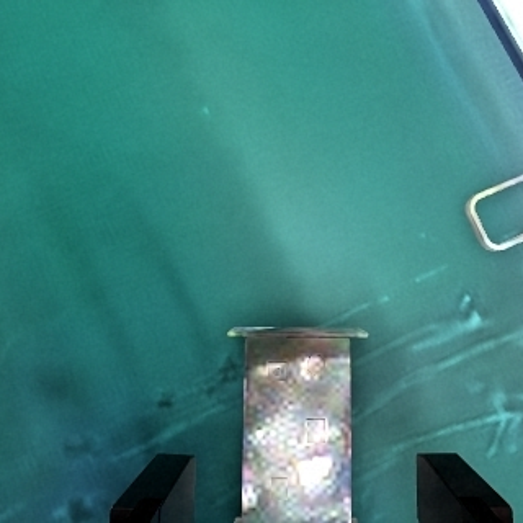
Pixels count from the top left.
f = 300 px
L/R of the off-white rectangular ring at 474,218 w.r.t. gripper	right
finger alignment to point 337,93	1 inch to the right, then 5 inches up
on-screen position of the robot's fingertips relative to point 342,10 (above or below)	below
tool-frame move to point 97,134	3 inches to the left, then 4 inches up, then 1 inch forward
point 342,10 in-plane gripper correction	1 inch to the right, then 6 inches up
